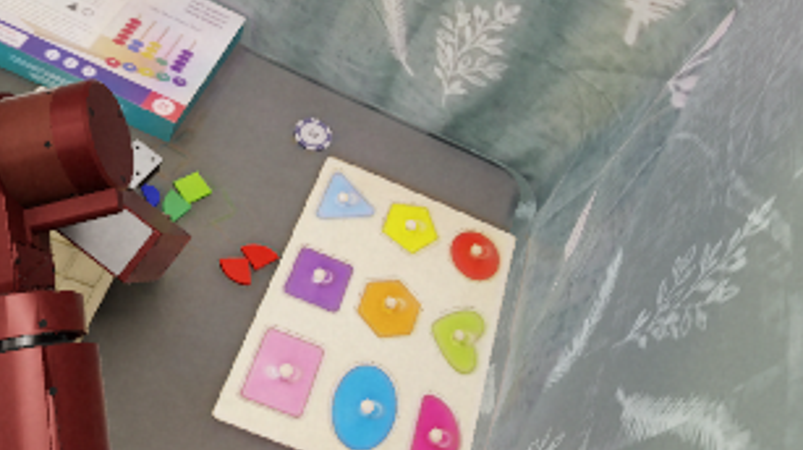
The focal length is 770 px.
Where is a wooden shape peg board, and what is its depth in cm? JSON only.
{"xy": [417, 362], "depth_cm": 71.3}
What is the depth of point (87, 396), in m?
0.35
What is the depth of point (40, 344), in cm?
35.1
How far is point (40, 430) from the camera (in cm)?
33.1
